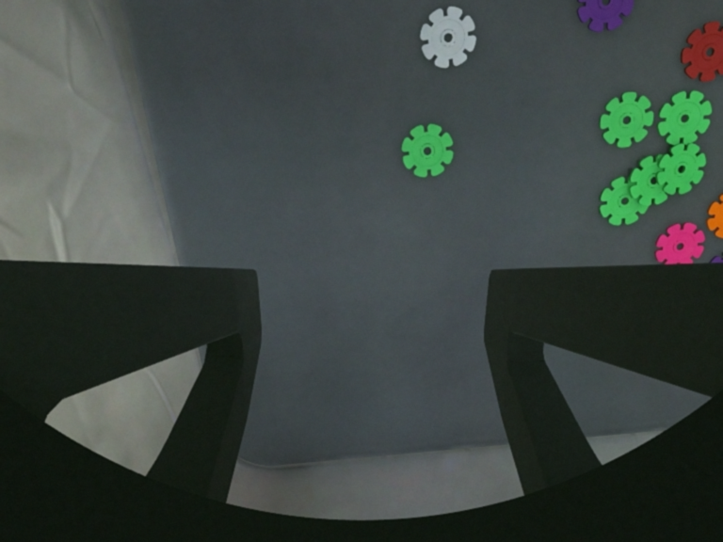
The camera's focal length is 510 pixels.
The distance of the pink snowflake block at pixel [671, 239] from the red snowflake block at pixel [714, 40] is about 4.7 in.
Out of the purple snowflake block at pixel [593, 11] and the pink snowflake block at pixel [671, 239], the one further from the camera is the pink snowflake block.
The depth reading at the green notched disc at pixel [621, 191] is 12.9 in.
